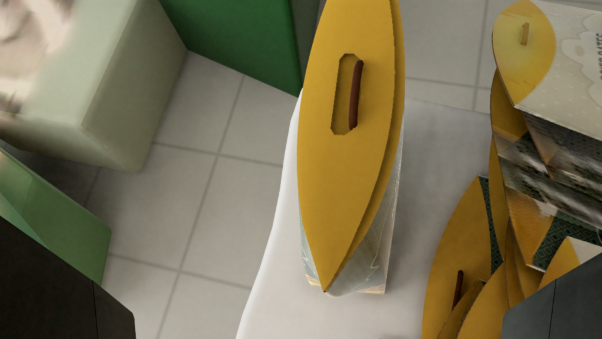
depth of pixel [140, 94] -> Its depth is about 42.8 inches.
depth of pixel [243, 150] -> Its depth is about 45.3 inches.
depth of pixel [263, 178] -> Its depth is about 44.0 inches.
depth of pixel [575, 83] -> Its depth is about 8.6 inches.
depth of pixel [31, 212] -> Its depth is about 34.0 inches.
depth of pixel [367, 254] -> Its depth is about 6.0 inches.
